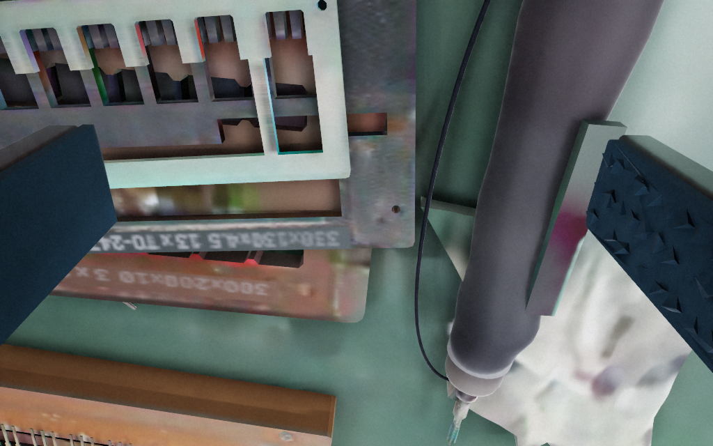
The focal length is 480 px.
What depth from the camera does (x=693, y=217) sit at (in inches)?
2.61

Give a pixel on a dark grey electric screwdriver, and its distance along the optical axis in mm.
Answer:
(570,127), 153 mm

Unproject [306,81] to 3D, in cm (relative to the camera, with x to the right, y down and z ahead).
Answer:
(-1.8, -5.1, 17.4)

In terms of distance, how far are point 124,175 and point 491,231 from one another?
0.14m

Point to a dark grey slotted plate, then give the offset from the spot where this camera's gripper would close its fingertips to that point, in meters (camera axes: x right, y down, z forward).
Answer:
(379, 71), offset (0.009, -0.044, 0.073)

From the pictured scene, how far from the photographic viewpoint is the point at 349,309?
0.23 metres

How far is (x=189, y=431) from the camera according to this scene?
0.818 feet

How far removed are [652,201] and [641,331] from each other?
18.3cm

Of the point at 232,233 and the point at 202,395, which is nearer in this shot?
the point at 232,233

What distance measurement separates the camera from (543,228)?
0.17m

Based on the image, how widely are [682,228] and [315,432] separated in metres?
0.22

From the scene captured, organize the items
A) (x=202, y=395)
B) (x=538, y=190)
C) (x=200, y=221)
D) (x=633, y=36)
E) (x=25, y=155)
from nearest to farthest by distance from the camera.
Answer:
(x=25, y=155) → (x=633, y=36) → (x=538, y=190) → (x=200, y=221) → (x=202, y=395)

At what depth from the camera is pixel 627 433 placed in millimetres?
248

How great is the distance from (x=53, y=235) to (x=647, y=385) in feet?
0.86

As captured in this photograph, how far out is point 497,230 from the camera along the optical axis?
17.8cm

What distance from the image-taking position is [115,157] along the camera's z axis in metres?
0.19

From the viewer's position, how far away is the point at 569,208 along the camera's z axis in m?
0.16

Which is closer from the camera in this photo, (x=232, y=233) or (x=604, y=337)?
(x=232, y=233)

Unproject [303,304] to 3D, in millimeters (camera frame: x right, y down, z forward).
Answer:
(-25, 38, 224)
